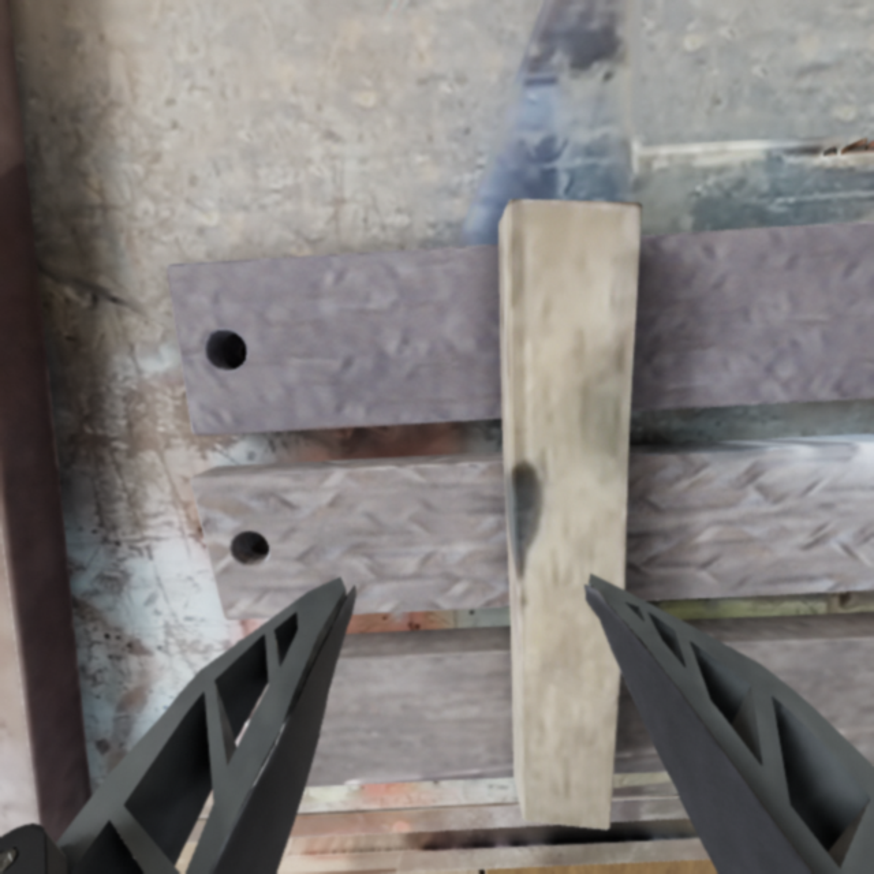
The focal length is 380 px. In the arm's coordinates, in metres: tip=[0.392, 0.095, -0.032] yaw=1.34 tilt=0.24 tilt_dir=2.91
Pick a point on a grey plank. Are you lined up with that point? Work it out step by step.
Grey plank: at (290, 518)
Where the gripper would land: (457, 514)
Offset right in the picture ~ -0.074 m
Offset up in the picture ~ -0.002 m
Picture right, in the arm's axes = (cos(yaw), sin(yaw)) = (cos(1.34), sin(1.34)) = (0.229, 0.973)
Picture up, in the arm's axes = (-sin(yaw), cos(yaw)) = (-0.973, 0.229)
Move = offset right * picture right + offset up * picture up = -0.074 * (0.229, 0.973) + (-0.002) * (-0.973, 0.229) = (-0.015, -0.072) m
Goal = tip + move = (0.392, 0.095) + (-0.015, -0.072) = (0.377, 0.023) m
Length of the move = sqrt((-0.015)**2 + (-0.072)**2) = 0.074 m
Lined up (within 0.02 m)? 0.074 >= 0.02, so no
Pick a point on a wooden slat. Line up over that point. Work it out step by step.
Wooden slat: at (564, 515)
Where the gripper would land: (457, 514)
Offset right in the picture ~ 0.039 m
Offset up in the picture ~ 0.007 m
Picture right, in the arm's axes = (cos(yaw), sin(yaw)) = (cos(1.34), sin(1.34)) = (0.229, 0.973)
Picture up, in the arm's axes = (-sin(yaw), cos(yaw)) = (-0.973, 0.229)
Move = offset right * picture right + offset up * picture up = 0.039 * (0.229, 0.973) + 0.007 * (-0.973, 0.229) = (0.002, 0.040) m
Goal = tip + move = (0.392, 0.095) + (0.002, 0.040) = (0.394, 0.135) m
Length of the move = sqrt(0.002**2 + 0.040**2) = 0.040 m
Lined up already (within 0.02 m)? 0.040 >= 0.02, so no
